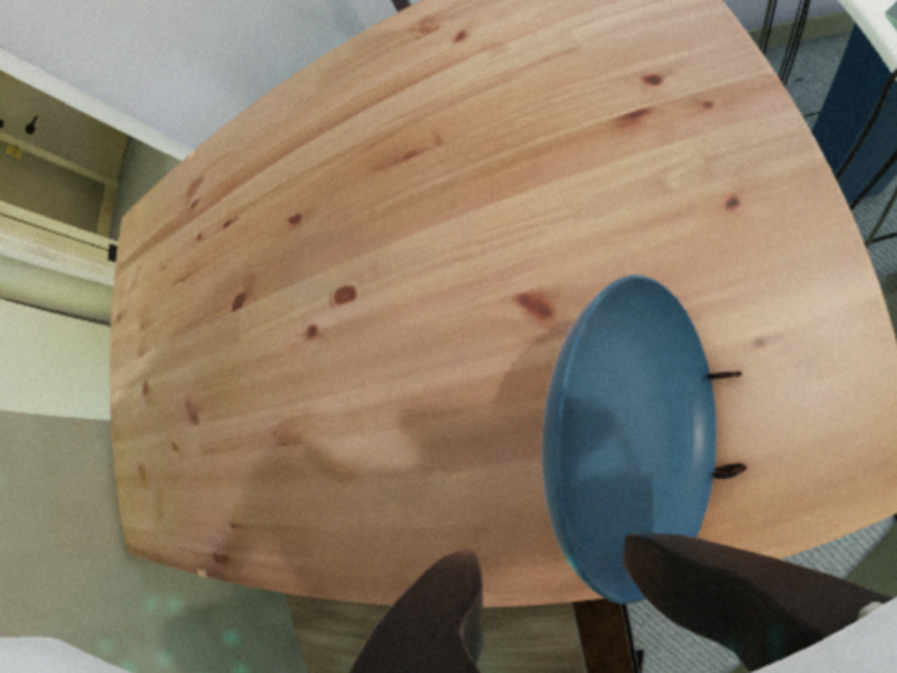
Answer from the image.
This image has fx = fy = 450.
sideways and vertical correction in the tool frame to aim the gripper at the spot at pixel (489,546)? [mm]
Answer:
3mm to the right, 86mm down
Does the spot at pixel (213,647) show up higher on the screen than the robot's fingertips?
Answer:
no
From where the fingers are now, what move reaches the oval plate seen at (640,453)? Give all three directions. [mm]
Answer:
89mm to the right, 13mm up, 130mm forward
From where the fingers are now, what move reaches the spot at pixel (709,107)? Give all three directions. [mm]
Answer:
205mm to the right, 306mm up, 159mm forward
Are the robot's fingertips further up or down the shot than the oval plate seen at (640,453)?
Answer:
down
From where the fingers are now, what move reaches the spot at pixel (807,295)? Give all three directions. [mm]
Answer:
252mm to the right, 120mm up, 132mm forward
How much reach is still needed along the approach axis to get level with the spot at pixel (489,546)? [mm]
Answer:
252mm
